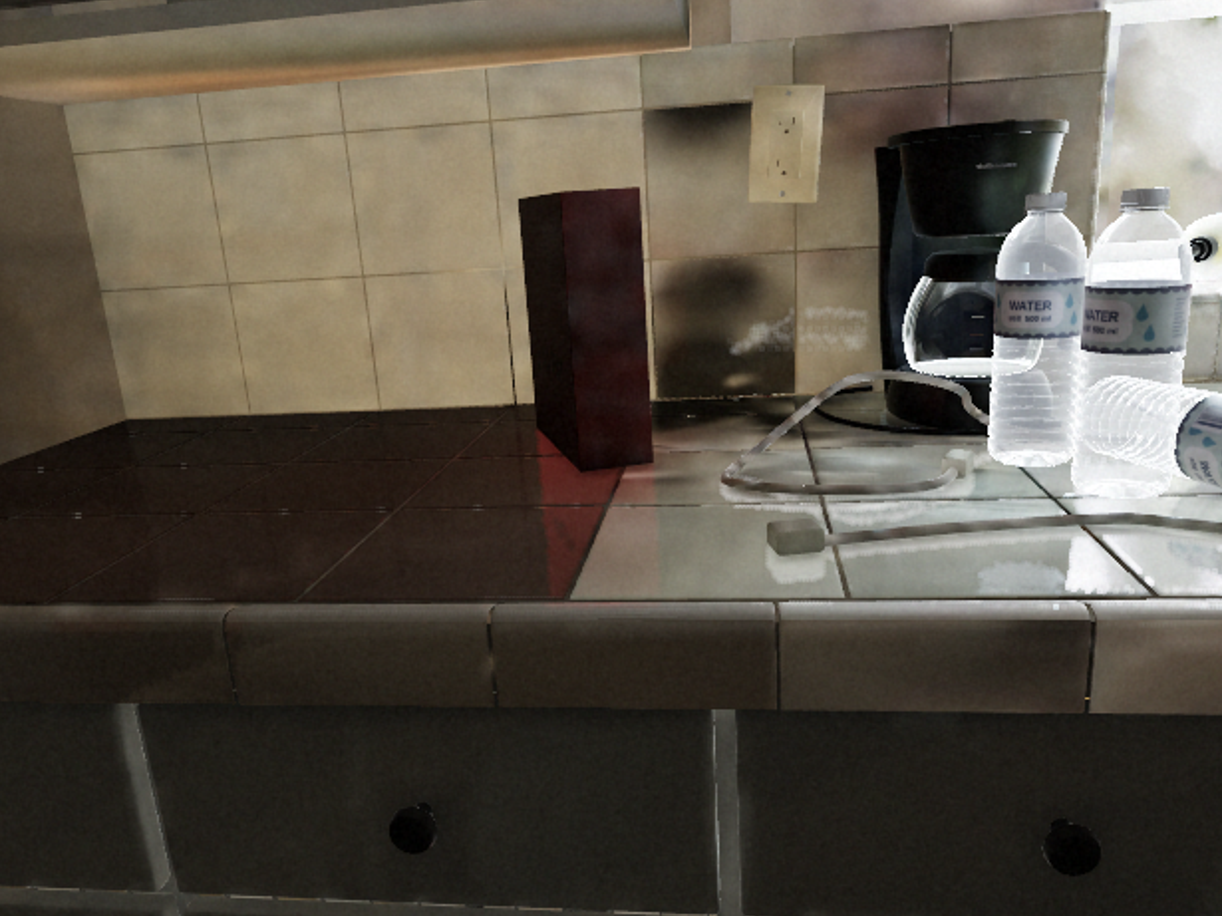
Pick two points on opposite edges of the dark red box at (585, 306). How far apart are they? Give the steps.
True size ≈ 22.1 cm
Edges: (578, 191), (595, 470)
Size in the image = √((595 - 578)² + (470 - 191)²) = 280 px
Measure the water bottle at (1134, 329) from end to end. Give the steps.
True size ≈ 18.6 cm
Edges: (1121, 498), (1144, 206)
Size in the image = √((1144 - 1121)² + (498 - 206)²) = 293 px
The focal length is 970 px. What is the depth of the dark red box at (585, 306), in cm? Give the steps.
Depth = focal length · true size / size in the image = 970 · 22.1 / 280 = 76.6 cm
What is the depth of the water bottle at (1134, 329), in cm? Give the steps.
Depth = focal length · true size / size in the image = 970 · 18.6 / 293 = 61.6 cm
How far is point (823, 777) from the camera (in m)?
0.538
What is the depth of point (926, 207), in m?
0.856
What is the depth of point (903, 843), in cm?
54.3
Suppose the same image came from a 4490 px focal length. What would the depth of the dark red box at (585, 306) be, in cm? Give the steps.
Depth = focal length · true size / size in the image = 4490 · 22.1 / 280 = 354.4 cm
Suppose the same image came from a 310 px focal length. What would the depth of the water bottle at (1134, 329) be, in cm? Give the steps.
Depth = focal length · true size / size in the image = 310 · 18.6 / 293 = 19.7 cm
